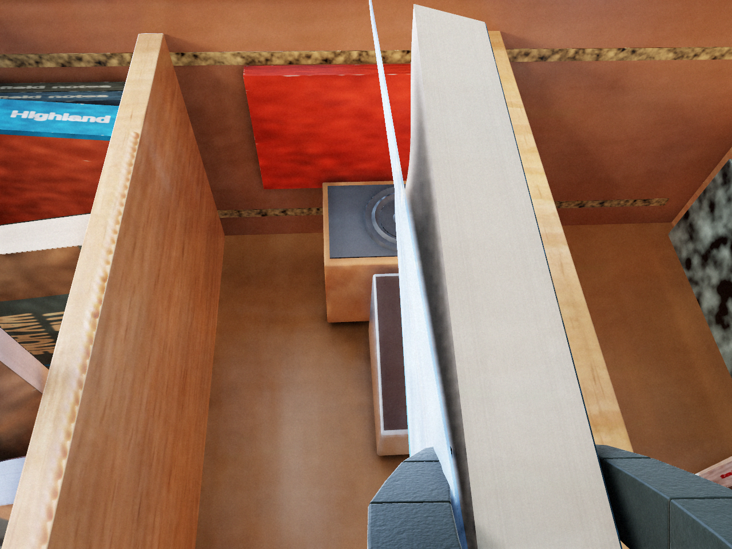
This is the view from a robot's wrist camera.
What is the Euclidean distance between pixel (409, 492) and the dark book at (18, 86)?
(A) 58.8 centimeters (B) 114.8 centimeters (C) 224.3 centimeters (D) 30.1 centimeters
(A)
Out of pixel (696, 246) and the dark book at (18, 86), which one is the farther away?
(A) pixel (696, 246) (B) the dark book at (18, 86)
(A)
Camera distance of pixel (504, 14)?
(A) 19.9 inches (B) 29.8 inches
(A)
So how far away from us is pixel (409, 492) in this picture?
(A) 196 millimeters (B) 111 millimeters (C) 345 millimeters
(B)
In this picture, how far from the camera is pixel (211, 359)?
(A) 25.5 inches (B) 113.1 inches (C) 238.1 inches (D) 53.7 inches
(A)
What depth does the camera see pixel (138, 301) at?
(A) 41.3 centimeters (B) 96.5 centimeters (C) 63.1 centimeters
(A)
